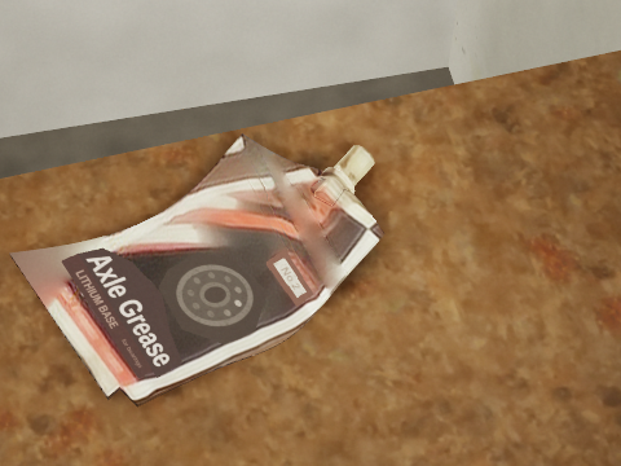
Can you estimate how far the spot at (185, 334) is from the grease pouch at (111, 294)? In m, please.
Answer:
0.05
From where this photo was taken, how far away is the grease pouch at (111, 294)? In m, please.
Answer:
1.22
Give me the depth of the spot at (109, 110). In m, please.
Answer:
2.29
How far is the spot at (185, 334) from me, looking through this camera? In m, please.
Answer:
1.21
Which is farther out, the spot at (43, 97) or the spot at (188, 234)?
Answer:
spot at (43, 97)
